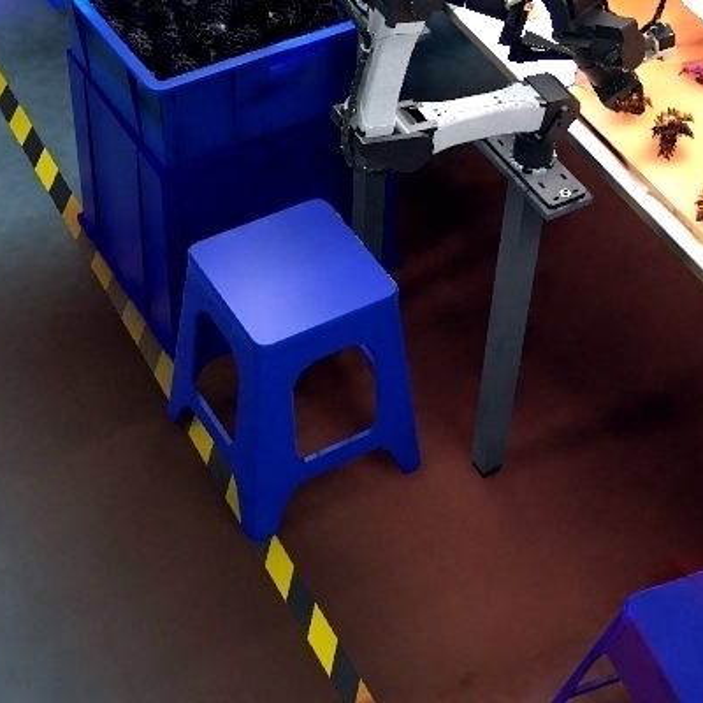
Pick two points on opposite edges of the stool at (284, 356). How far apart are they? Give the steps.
True span: about 46.3 cm
Endpoints: (226, 230), (335, 465)
Span in the image = sqrt((335 - 226)^2 + (465 - 230)^2) = 259 px
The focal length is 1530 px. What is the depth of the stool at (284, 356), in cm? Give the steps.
Distance from the camera = focal length * true span / span in the image = 1530 * 46.3 / 259 = 273.5 cm
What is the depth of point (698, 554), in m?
2.790
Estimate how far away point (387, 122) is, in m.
2.055
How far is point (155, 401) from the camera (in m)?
2.968
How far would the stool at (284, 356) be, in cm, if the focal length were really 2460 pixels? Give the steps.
Distance from the camera = focal length * true span / span in the image = 2460 * 46.3 / 259 = 439.8 cm
